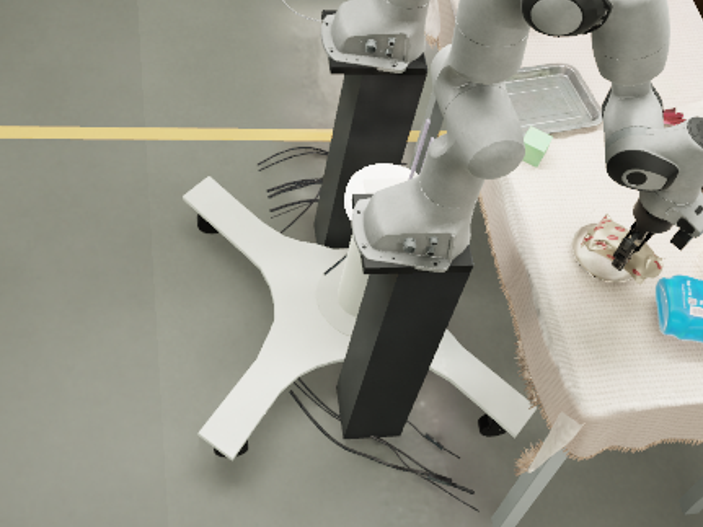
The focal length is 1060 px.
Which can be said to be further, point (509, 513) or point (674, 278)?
point (509, 513)

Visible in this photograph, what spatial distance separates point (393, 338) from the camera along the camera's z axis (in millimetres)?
2165

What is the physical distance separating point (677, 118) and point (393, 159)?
25.23 inches

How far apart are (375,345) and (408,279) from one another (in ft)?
0.791

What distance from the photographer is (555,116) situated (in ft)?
7.294

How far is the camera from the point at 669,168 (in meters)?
1.669

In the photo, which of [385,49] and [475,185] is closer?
[475,185]

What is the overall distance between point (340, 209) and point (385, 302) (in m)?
0.592

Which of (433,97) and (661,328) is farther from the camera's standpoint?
(433,97)

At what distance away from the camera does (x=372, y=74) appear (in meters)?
2.216

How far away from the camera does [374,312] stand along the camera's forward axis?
217.4 cm

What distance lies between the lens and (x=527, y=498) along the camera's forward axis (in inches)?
90.37

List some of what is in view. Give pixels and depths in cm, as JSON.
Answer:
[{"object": "green cube", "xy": [535, 144], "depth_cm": 210.3}]

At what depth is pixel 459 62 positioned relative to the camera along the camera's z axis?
5.200 ft

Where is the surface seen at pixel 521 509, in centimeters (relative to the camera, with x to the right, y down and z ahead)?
(37.5, 54.5, 235.0)

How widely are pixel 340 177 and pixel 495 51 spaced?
3.322 feet

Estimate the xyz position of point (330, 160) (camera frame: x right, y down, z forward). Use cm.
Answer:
(-5.2, -25.4, 262.6)

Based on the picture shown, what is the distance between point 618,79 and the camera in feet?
4.996
